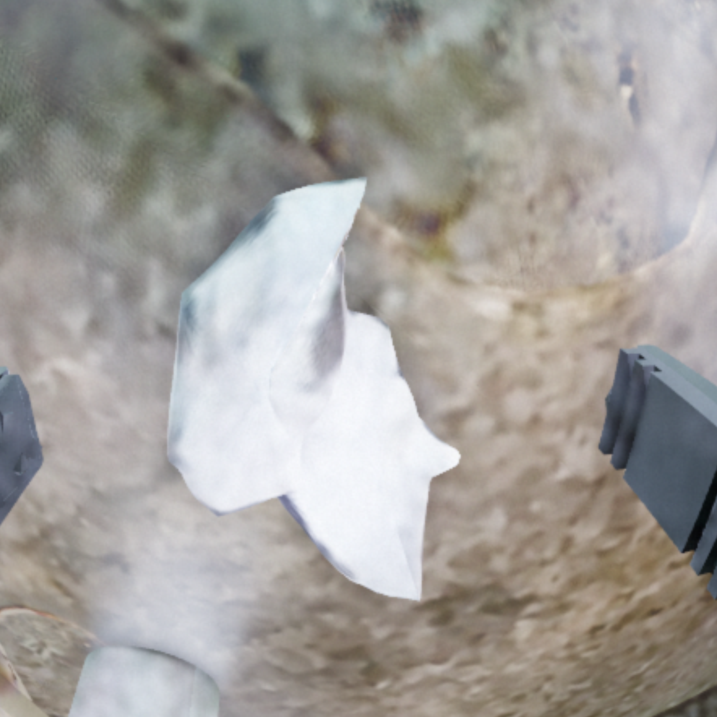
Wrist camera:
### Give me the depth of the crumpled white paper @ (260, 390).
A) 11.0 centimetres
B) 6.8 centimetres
A

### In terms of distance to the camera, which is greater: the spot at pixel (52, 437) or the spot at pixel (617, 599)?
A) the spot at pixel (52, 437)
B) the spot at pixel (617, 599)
B

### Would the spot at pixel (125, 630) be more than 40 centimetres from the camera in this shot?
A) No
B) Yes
A

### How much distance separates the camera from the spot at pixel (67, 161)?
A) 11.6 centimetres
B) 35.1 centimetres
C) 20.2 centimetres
A

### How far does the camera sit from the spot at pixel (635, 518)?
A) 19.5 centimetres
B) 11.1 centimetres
A

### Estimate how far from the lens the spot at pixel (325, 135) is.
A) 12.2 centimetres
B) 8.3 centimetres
A

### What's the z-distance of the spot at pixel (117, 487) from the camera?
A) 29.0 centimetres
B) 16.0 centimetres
B

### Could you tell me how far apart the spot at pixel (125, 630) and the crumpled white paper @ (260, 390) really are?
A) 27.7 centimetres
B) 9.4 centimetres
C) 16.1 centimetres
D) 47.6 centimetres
C

